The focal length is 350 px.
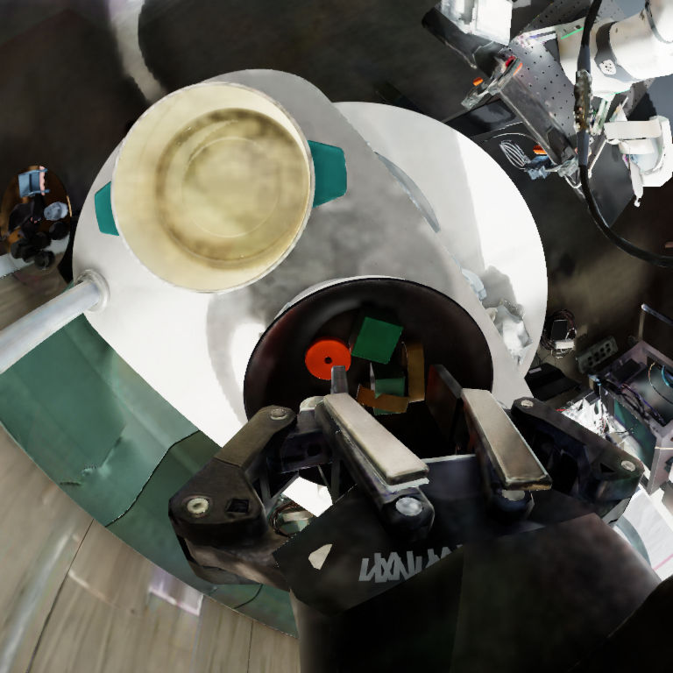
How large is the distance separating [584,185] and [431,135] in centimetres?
58.8

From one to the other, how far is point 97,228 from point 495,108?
920 mm

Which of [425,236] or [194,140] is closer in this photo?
[194,140]

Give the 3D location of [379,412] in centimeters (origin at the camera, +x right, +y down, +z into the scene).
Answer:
(3.4, 6.0, 26.8)

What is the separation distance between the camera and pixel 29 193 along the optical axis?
0.870m

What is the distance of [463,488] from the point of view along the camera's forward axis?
81mm

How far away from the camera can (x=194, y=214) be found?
230mm

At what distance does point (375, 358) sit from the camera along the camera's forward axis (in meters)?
0.257

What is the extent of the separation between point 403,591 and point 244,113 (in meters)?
0.260

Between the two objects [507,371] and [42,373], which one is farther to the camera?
[42,373]

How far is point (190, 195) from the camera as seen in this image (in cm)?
22.4

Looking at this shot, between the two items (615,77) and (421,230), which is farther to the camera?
(615,77)

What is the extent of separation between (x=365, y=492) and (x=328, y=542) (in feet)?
0.049

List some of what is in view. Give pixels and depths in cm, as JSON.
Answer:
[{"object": "green block", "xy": [366, 341], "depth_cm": 25.0}, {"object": "cream pot", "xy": [218, 220], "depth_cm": 23.3}, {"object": "long brown band", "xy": [415, 381], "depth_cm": 26.8}]

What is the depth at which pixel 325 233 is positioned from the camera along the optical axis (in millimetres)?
269

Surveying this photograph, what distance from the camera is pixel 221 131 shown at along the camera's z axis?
207 millimetres

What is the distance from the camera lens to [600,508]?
0.233ft

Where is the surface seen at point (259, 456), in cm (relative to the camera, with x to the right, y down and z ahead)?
(-2.2, 3.5, 9.4)
